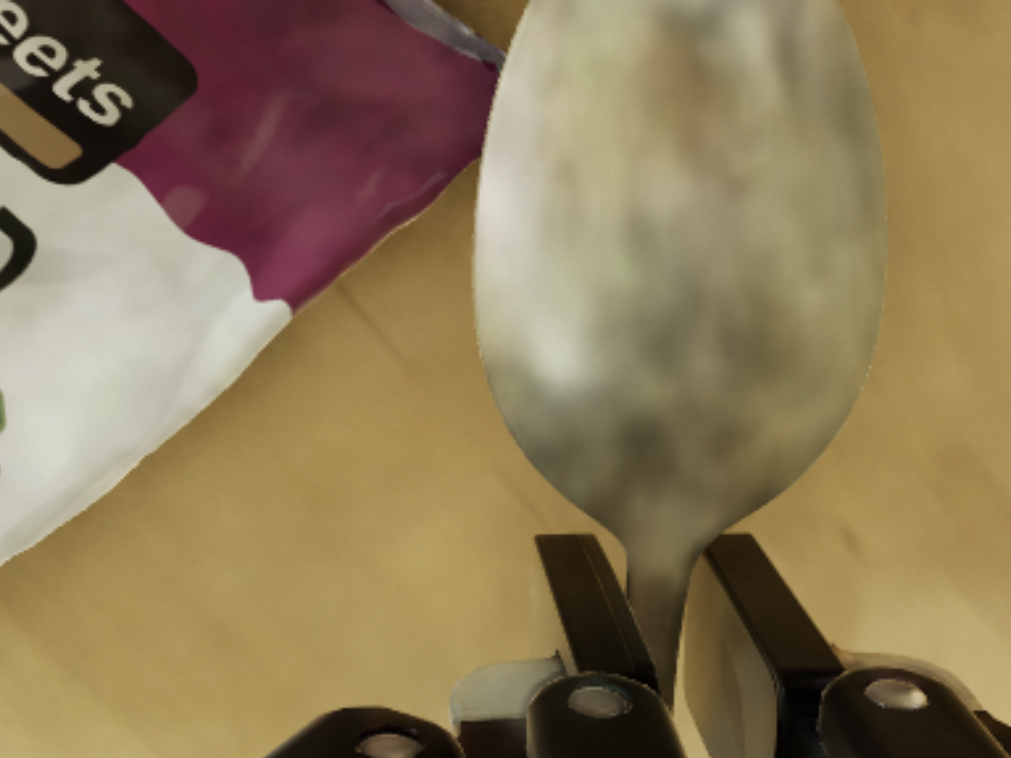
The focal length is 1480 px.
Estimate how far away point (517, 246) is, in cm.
14.6
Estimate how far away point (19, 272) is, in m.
0.161
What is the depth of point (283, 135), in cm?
16.4
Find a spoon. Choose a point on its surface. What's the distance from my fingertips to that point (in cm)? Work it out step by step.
Where the fingertips would meet: at (639, 609), depth ≈ 17.0 cm
Spoon: at (722, 177), depth ≈ 14.2 cm
Forward = object depth − fingertip depth = 14.2 − 17.0 = -2.8 cm
Right of the fingertips ≈ 0.3 cm
Down from the fingertips ≈ -4.4 cm
Total distance = √(forward² + right² + down²) = √((-2.8)² + 0.3² + (-4.4)²) = 5.2 cm
